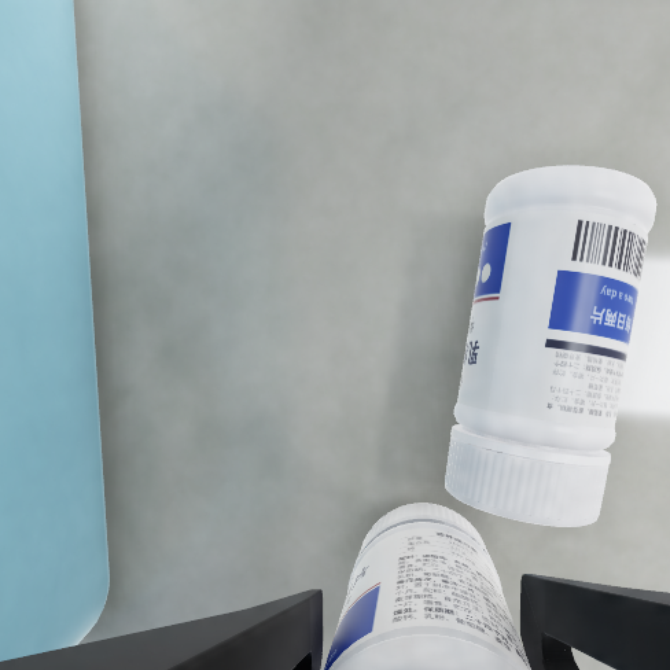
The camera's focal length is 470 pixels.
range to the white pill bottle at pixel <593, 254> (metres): 0.111
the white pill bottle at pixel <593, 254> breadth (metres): 0.041
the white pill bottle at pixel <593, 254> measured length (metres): 0.071
